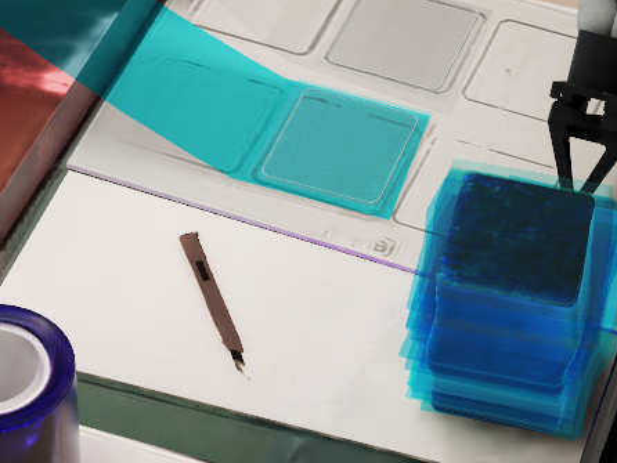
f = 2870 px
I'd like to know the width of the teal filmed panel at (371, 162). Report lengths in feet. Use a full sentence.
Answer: Edge to edge, the teal filmed panel at (371, 162) spans about 0.4 feet.
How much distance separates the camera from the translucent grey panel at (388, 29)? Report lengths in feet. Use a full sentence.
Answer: The z-distance from the camera to the translucent grey panel at (388, 29) is 8.3 feet.
